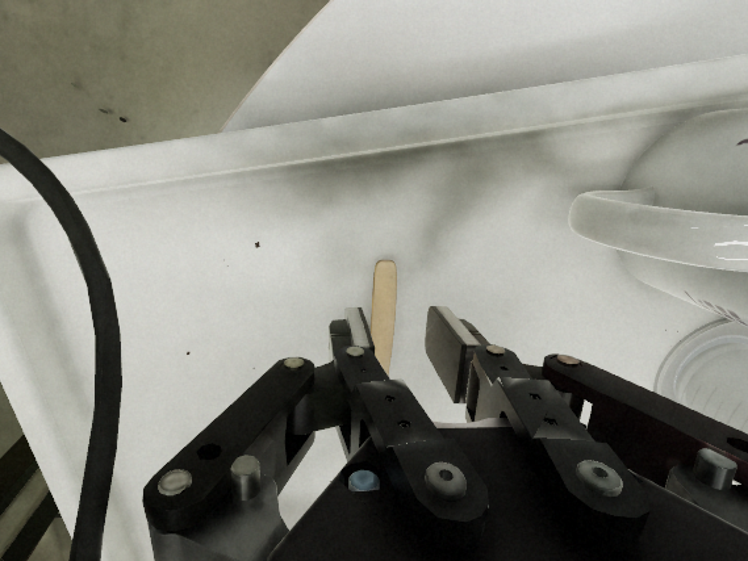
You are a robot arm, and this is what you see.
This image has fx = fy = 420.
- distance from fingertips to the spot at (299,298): 5.1cm
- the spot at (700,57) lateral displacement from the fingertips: Right 13.0cm
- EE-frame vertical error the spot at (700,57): Up 10.6cm
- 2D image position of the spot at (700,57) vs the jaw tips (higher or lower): Higher
